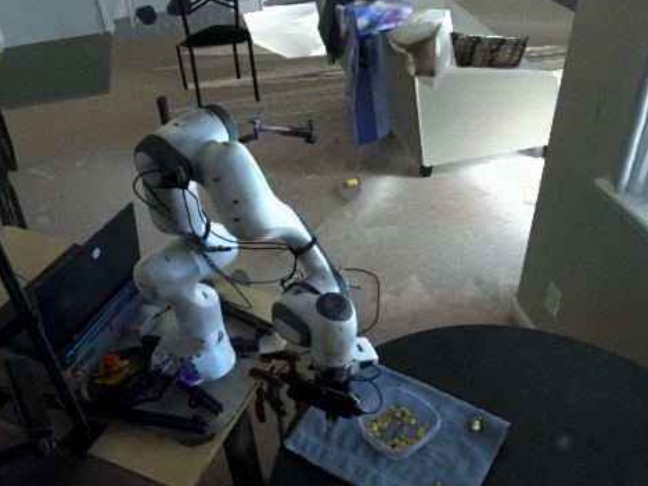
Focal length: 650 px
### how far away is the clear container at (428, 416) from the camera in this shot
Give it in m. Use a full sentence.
Seen from the camera, the clear container at (428, 416) lies at a depth of 1.48 metres.

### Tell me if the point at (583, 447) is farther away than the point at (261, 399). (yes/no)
no

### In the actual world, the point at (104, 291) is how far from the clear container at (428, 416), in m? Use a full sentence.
The direct distance between the point at (104, 291) and the clear container at (428, 416) works out to 0.92 metres.

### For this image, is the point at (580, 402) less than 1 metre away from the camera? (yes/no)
no

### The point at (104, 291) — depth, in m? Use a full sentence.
The estimated depth of the point at (104, 291) from the camera is 1.74 metres.

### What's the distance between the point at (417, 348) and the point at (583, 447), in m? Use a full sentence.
As the crow flies, the point at (417, 348) to the point at (583, 447) is 0.45 metres.

